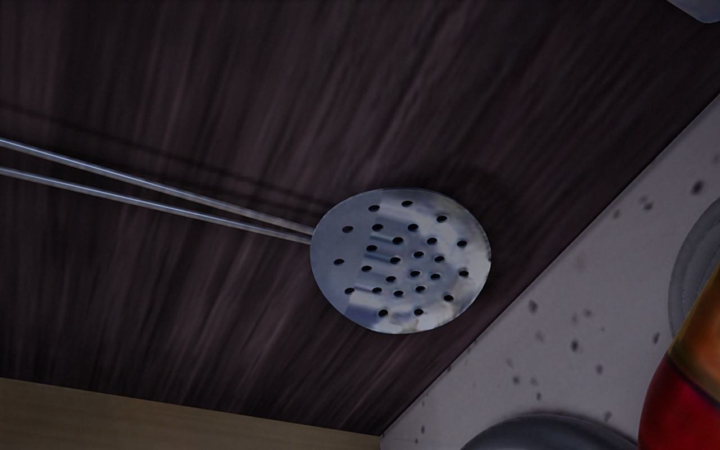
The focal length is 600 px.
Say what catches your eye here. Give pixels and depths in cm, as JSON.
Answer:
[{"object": "silver slotted skimmer", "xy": [329, 240], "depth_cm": 16.0}]

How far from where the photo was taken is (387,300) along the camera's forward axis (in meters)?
0.18

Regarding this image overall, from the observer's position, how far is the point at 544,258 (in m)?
0.19

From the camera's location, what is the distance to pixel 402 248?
165mm

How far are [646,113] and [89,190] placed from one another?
0.447 ft

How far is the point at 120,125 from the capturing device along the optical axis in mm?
143

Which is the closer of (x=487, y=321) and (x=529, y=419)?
(x=529, y=419)

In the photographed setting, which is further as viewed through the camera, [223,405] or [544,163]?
[223,405]

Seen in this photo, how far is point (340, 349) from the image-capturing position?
21.6 cm

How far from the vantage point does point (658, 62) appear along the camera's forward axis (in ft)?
0.45

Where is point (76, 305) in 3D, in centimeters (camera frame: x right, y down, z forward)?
(-9.0, 2.5, 19.1)

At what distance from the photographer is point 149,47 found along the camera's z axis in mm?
130

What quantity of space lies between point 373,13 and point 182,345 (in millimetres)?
136

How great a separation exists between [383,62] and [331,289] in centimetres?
6.9

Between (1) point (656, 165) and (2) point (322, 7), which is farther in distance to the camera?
(1) point (656, 165)

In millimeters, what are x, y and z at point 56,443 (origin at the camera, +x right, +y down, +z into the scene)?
(-106, 77, 211)

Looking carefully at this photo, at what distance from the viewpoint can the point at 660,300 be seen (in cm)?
14.6
